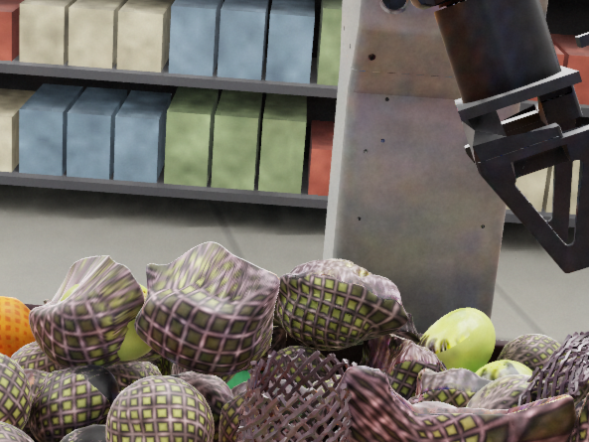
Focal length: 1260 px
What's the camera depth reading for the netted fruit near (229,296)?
871 millimetres
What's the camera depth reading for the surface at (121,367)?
1039 millimetres
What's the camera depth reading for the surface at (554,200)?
762 millimetres
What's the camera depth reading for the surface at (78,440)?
848 millimetres
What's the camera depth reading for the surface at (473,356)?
1147 millimetres
